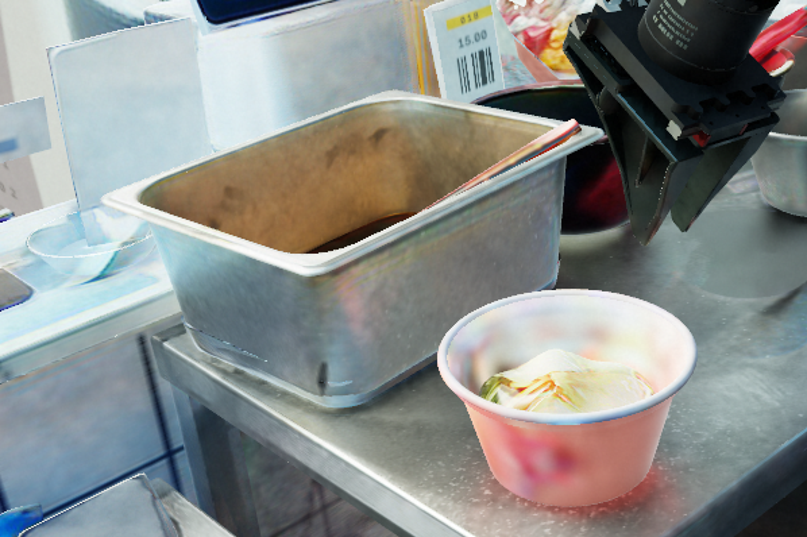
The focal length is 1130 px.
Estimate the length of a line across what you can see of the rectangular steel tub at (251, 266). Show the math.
True span ≈ 33.3 cm
Opposite edges: (181, 318), (565, 174)
Span in the image = √((565 − 181)² + (318 − 174)²) = 410 px
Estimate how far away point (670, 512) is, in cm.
71.6
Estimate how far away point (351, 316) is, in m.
0.800
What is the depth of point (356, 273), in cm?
78.7
